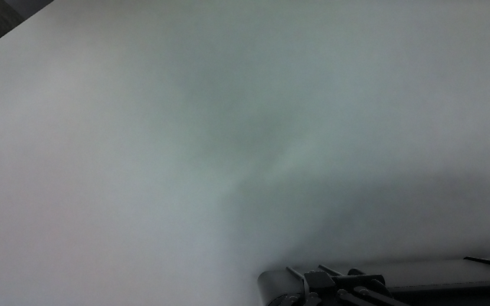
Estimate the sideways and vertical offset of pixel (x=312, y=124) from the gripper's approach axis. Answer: 0.030m right, 0.097m up
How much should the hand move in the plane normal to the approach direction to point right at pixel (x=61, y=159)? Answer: 0.194m left, 0.066m up
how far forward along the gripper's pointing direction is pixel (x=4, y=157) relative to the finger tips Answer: approx. 0.102m
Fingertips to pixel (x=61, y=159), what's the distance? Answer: approx. 0.230m
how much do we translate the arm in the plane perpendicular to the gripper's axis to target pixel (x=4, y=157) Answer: 0.240m left, 0.067m up
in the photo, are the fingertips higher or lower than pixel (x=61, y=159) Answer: lower
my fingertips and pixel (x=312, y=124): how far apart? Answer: approx. 0.161m
